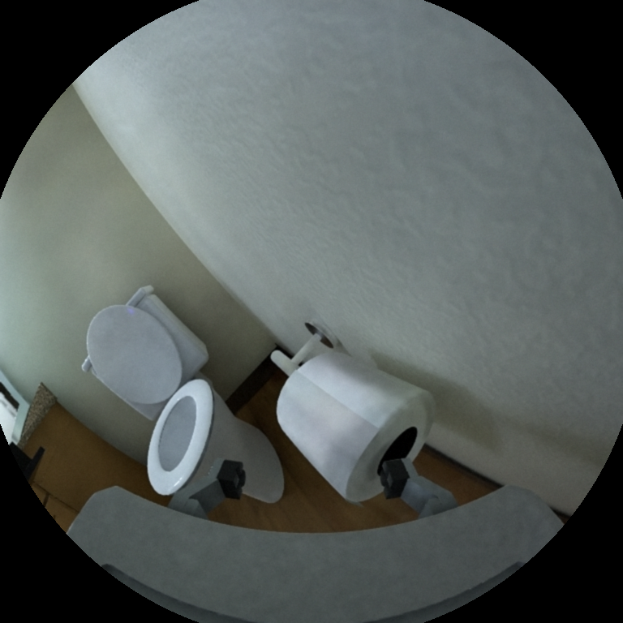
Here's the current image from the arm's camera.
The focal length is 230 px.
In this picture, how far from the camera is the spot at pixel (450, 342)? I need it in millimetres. 117 millimetres.
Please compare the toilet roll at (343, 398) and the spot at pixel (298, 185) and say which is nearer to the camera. The spot at pixel (298, 185).
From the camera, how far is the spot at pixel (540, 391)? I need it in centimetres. 7.4 centimetres.
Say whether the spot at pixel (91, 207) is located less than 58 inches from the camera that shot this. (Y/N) Y.
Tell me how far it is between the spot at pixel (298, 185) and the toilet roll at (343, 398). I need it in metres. 0.139 metres.
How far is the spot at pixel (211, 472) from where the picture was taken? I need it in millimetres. 89 millimetres.
